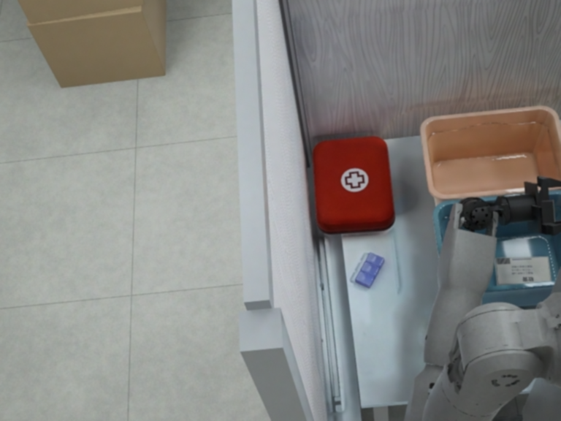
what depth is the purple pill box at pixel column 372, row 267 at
around 2.10 meters
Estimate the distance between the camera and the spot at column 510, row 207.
around 1.79 meters
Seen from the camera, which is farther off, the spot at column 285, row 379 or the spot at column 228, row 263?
the spot at column 228, row 263
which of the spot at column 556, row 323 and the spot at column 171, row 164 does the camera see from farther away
the spot at column 171, row 164
